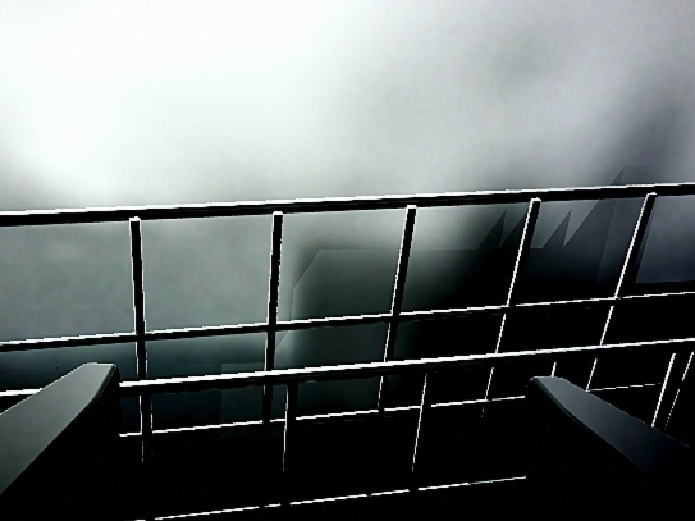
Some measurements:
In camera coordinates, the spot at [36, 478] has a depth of 7.7 centimeters.
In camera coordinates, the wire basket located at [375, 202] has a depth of 18.2 centimeters.
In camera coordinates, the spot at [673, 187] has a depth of 20.0 centimeters.
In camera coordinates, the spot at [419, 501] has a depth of 32.0 centimeters.
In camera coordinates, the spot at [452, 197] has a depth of 18.7 centimeters.
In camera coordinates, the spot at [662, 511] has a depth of 8.0 centimeters.
